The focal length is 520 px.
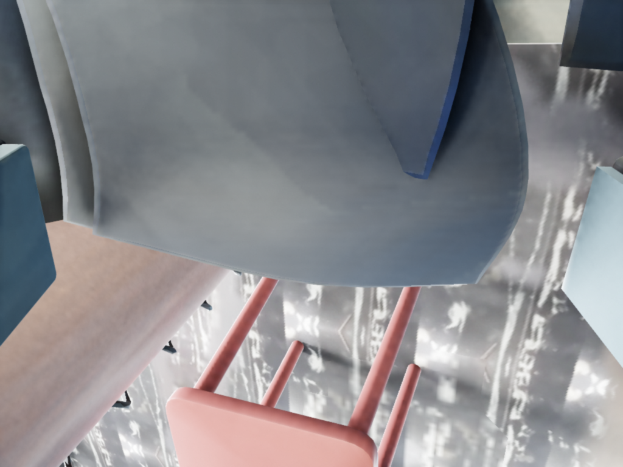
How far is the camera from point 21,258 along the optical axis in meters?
0.071

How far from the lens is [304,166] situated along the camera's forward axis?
8.4cm

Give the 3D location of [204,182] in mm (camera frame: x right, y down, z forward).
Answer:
(-18, -8, 86)

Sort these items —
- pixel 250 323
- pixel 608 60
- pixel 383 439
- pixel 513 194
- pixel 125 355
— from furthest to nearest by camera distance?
pixel 383 439 > pixel 250 323 > pixel 125 355 > pixel 513 194 > pixel 608 60

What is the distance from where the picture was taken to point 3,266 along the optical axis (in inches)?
2.63

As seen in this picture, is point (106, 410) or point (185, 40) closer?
point (185, 40)

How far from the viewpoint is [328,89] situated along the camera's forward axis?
0.079 m

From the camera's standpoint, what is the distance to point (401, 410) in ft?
3.315

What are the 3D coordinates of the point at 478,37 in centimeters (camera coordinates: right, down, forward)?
(2.4, -2.9, 7.6)

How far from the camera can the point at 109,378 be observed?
350 millimetres

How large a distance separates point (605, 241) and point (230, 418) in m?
0.682

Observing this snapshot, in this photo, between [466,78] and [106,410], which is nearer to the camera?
[466,78]

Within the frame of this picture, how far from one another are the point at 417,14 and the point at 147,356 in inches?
14.72

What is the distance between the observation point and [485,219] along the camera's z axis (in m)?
0.089

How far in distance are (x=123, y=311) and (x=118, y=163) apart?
298 mm

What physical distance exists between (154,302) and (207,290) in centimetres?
8.9

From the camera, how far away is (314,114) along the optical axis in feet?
0.265
